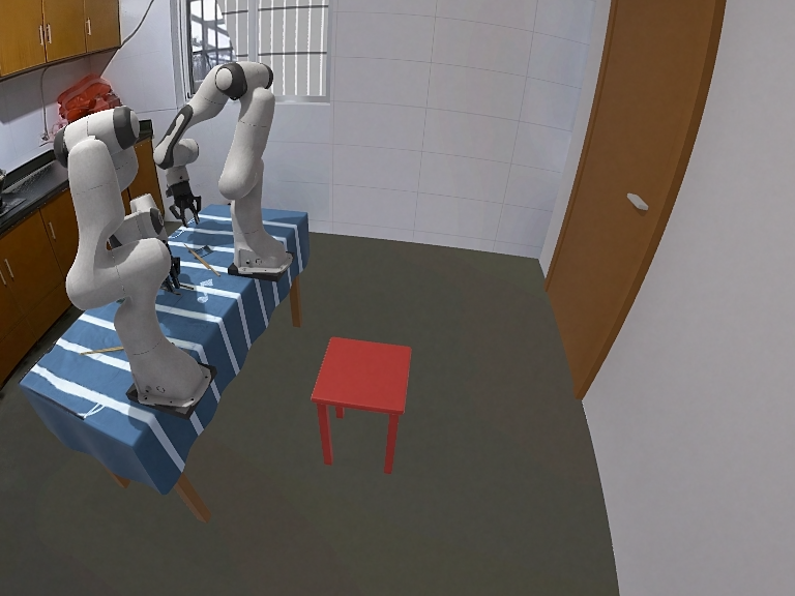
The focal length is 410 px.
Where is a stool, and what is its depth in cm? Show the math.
Location: (377, 373)
Edges: (311, 398), (404, 411)
Span in pixels = √((404 - 311)² + (411 - 398)²) = 94 px
Physical span ≈ 29.6 cm
Depth = focal length × physical span / span in pixels = 410 × 29.6 / 94 = 129.1 cm
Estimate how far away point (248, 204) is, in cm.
128.9
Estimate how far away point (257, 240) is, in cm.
134.9
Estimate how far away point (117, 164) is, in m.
0.810
